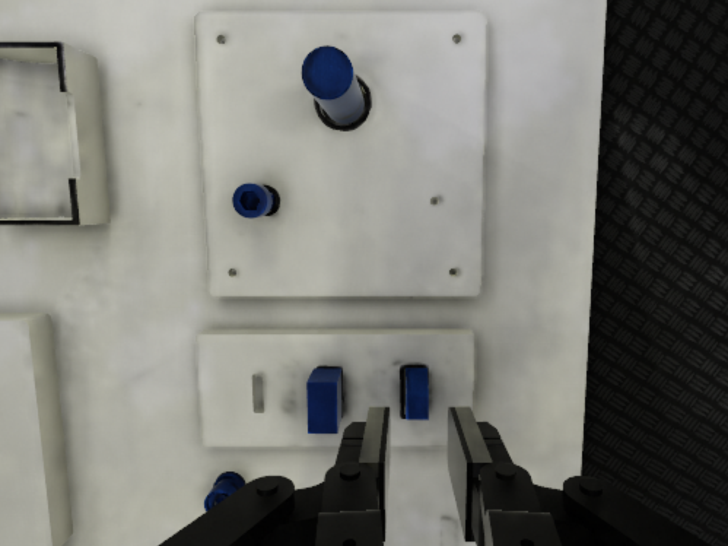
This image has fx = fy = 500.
Which one is farther, camera-wise: the blue block @ (417, 393) or the blue upright peg @ (336, 70)?
blue block
For this image, determine the depth of pixel (276, 453). Report lengths in inches. Number only.
8.9
What distance is there between the blue upright peg @ (336, 70) and the blue block @ (417, 393)? Report lengths in inches. Number only.
4.7
